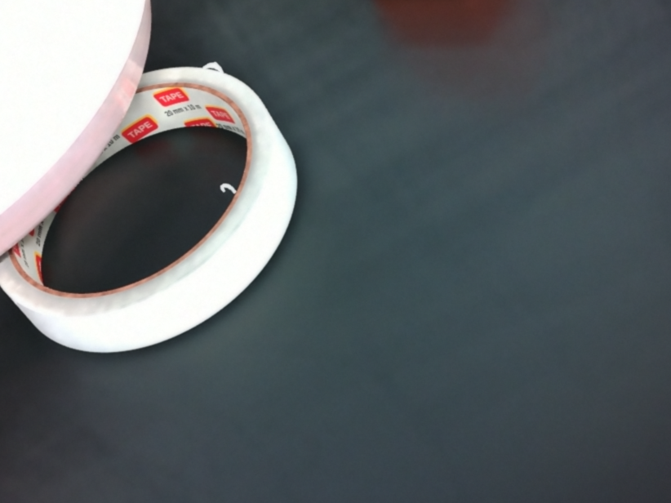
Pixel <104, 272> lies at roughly 48 centimetres from the camera.
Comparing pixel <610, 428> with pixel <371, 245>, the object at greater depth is pixel <371, 245>.
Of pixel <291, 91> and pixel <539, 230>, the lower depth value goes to pixel <539, 230>.
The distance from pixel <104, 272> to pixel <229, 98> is 6 centimetres.
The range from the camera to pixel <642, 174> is 42 centimetres.
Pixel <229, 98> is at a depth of 48 centimetres.
